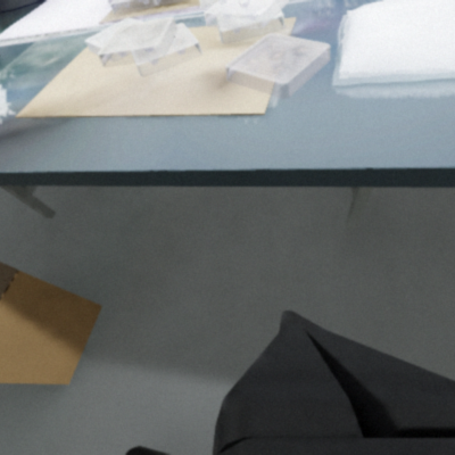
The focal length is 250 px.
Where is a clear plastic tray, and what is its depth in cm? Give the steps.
Location: (266, 61)
Edge pixels: (235, 57), (316, 73)
Apparent span = sqrt((316 - 235)^2 + (73 - 57)^2) = 83 px
True span ≈ 10.8 cm
Depth = focal length * true span / apparent span = 250 * 10.8 / 83 = 32.5 cm
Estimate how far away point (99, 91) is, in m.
0.387
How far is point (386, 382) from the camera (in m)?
0.044
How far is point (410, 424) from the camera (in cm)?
3.4
